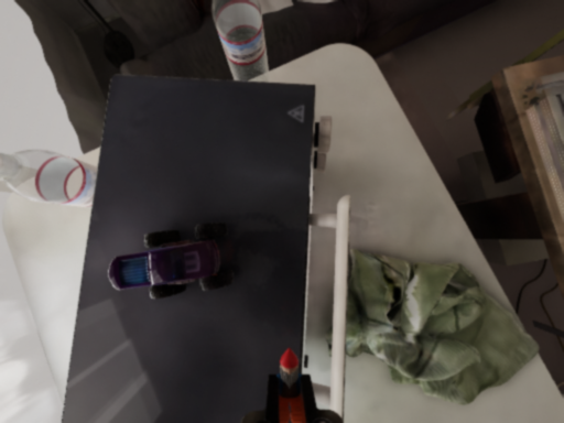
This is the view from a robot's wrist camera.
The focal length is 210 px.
Query: Give me the range from the camera to the water bottle seen at (45, 166). (Unit: cm)
Result: ~24.0cm
Query: How far into the scene is pixel (325, 316), counting from the camera in cm?
Result: ~38.0cm
Query: How far does pixel (299, 251) lie from the point of view of this shot in cm?
Result: ~19.0cm
Query: Of the toy car seen at (177, 259) and pixel (478, 32), which has the smaller depth?
Result: The toy car seen at (177, 259)
Query: Compute the norm of the vector from the green towel seen at (422, 324) to pixel (328, 137). (Unit: cm)
Result: ~33.3cm
Query: Is distance camera to the green towel seen at (422, 324) smaller than 46cm? True or false?
Result: True
Query: What distance separates pixel (299, 66) from the camera in cm?
Result: ~42.7cm
